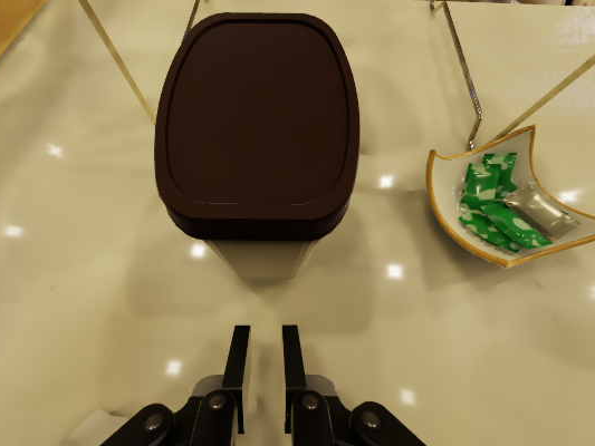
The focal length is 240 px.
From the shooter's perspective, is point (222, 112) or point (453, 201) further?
point (453, 201)

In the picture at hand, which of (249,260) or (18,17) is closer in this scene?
(249,260)

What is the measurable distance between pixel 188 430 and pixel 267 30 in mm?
148

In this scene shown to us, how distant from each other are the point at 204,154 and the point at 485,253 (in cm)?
16.4

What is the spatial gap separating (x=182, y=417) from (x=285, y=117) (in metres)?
0.107

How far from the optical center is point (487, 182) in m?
0.193

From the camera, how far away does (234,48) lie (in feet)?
0.299

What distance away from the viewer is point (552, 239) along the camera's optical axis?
177mm

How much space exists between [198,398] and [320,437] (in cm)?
4.5

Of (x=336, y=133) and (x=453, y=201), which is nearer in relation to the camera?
(x=336, y=133)

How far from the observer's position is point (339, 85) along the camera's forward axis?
0.289 feet

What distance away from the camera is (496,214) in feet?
0.594

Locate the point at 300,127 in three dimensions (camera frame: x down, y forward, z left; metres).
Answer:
(-0.032, 0.079, 0.000)

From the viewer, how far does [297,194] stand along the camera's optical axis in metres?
0.070

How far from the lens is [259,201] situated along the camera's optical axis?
0.068 meters

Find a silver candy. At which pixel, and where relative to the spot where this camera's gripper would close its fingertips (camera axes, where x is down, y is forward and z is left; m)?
(522, 200), offset (-0.080, 0.056, -0.168)

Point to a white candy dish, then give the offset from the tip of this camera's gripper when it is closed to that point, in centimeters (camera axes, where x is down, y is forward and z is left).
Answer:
(445,185), offset (-9.3, 7.2, -12.8)

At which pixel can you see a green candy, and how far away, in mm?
(519, 234), 171 mm

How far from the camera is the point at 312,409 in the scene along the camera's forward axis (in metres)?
0.080

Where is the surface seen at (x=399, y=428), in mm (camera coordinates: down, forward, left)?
(61, 77, -29)
